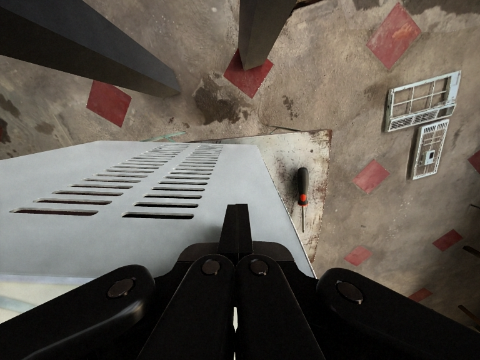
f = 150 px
How much lateral travel brings the tool tip in line with the spot at pixel (x=135, y=142)? In inches, please. Count right as positive.
-8.6

Which way and how far, on each of its three axes, should the hand travel to reach the spot at pixel (x=217, y=171)? In inches, please. Count right and down and forward as positive.
[-1.0, -0.4, 4.0]

Is the spot at pixel (x=77, y=209) on the gripper's line, within 2 inches?
no

Gripper vs the spot at pixel (x=135, y=142) in the camera picture: move up or move down to point straight at it?
up

Give the along-axis distance from the fingertip plane to the spot at pixel (x=77, y=209). In inches, please.
0.9

